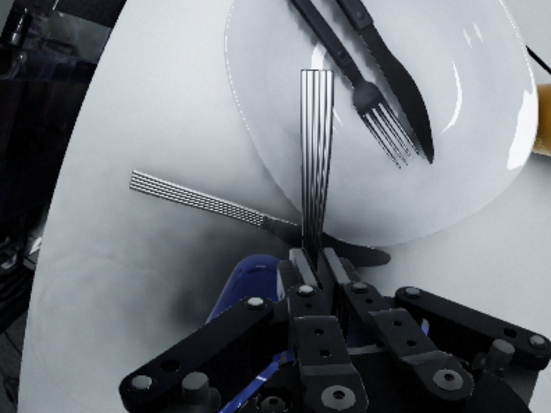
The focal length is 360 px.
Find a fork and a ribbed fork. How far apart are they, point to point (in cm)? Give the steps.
Fork: at (363, 103), depth ≈ 23.2 cm
Ribbed fork: at (319, 110), depth ≈ 14.4 cm
Difference in the image plane ≈ 6.2 cm
Depth difference = 23.2 − 14.4 = 8.8 cm
Straight-line distance = √(difference in the image plane² + depth difference²) = √(6.2² + 8.8²) = 10.8 cm
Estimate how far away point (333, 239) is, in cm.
26.7
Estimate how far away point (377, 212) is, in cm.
23.1
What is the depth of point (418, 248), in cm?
26.6
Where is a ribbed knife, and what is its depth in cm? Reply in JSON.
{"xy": [295, 235], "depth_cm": 26.8}
